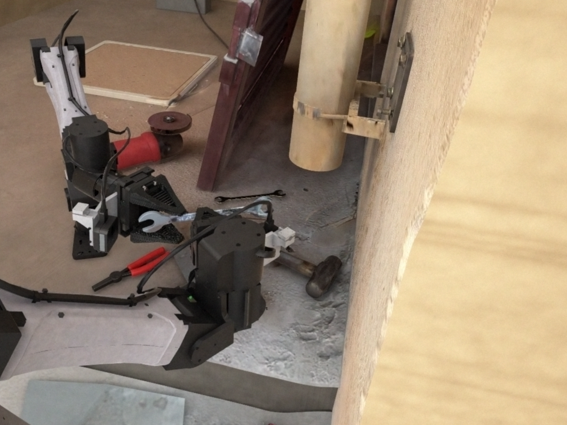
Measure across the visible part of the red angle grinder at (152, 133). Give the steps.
Actual size ≈ 12.3 cm
Opposite edges: (149, 117), (158, 161)
Size in pixels = √((158 − 149)² + (161 − 117)²) = 45 px
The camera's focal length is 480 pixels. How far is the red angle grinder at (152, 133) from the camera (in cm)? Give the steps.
Depth = focal length × actual size / size in pixels = 480 × 12.3 / 45 = 131.2 cm
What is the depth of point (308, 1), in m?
0.79
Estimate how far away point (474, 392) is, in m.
0.48
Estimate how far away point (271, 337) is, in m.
0.86
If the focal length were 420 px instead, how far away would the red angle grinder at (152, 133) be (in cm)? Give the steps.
Depth = focal length × actual size / size in pixels = 420 × 12.3 / 45 = 114.8 cm
